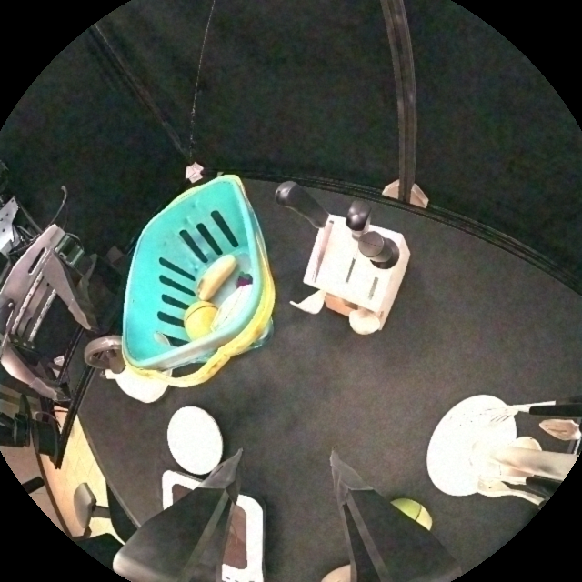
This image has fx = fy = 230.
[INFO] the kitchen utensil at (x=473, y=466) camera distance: 0.10 metres
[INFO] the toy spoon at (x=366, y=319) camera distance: 0.20 metres
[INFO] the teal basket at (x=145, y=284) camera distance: 0.27 metres
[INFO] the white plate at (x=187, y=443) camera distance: 0.25 metres
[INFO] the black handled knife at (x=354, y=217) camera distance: 0.11 metres
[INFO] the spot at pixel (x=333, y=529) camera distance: 0.16 metres
